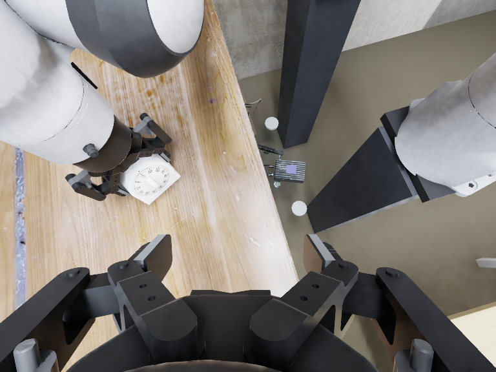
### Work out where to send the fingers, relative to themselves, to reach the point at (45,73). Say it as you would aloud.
Left: six inches, up: five inches and forward: two inches.

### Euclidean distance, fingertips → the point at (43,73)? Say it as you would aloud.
Seven inches.

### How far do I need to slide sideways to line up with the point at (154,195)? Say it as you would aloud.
Left: six inches.

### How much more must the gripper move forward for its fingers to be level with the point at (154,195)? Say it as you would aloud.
Eleven inches.

